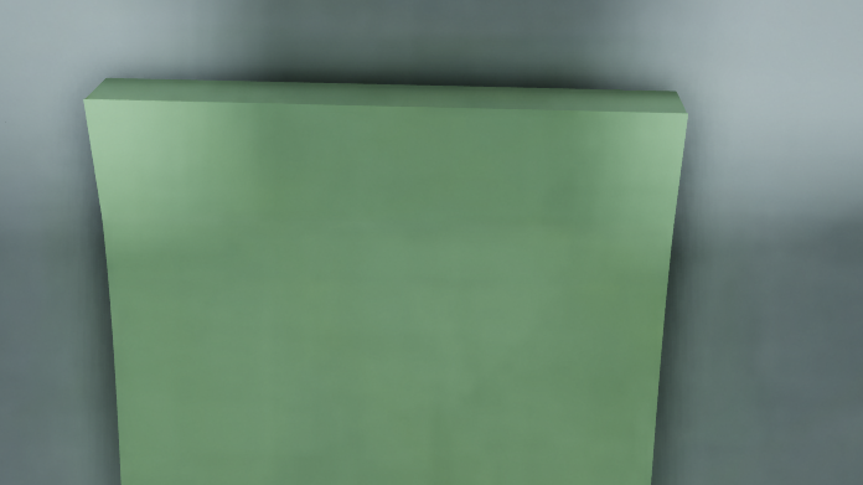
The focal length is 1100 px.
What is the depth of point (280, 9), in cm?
14.2
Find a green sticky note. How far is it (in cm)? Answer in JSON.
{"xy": [303, 359], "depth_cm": 15.3}
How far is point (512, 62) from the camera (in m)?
0.144
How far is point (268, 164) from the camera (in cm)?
14.3
